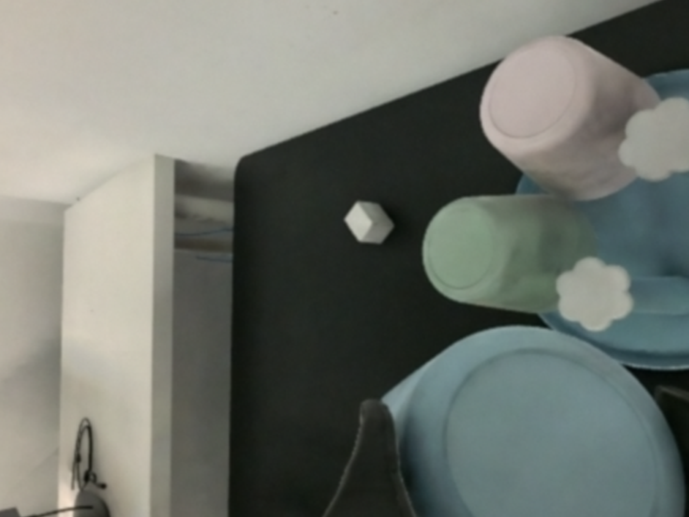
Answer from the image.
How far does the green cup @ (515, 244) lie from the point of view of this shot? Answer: ~24.9 centimeters
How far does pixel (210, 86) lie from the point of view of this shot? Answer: ~47.9 centimeters
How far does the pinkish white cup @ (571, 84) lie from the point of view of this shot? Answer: ~23.0 centimeters
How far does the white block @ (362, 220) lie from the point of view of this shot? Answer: ~47.6 centimeters
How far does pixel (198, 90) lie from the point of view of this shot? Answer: ~49.1 centimeters
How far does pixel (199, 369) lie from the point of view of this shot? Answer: ~137.5 centimeters
